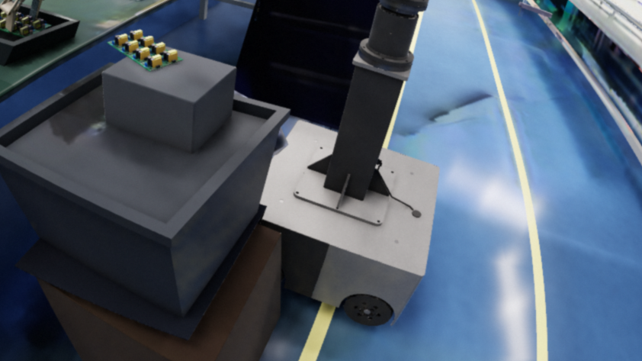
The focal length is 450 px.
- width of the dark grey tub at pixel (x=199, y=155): 48 cm
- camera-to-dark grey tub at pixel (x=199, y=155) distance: 78 cm
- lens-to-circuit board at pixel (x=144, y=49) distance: 82 cm
